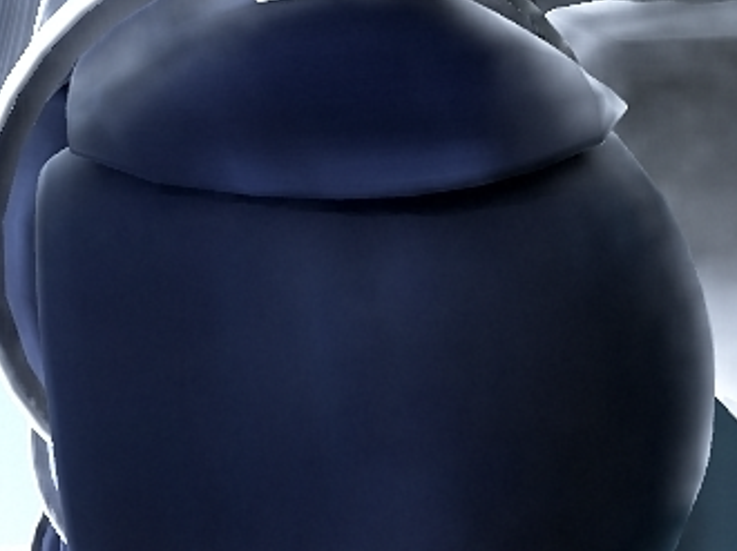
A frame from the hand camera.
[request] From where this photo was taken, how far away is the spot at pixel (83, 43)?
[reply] 190 mm.
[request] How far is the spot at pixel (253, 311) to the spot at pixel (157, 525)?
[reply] 25 mm.
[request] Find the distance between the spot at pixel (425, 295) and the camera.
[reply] 120 mm.
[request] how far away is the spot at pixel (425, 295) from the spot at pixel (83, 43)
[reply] 94 mm.
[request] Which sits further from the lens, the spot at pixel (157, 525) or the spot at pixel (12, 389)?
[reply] The spot at pixel (12, 389).
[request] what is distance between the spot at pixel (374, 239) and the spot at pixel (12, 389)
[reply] 107 mm.
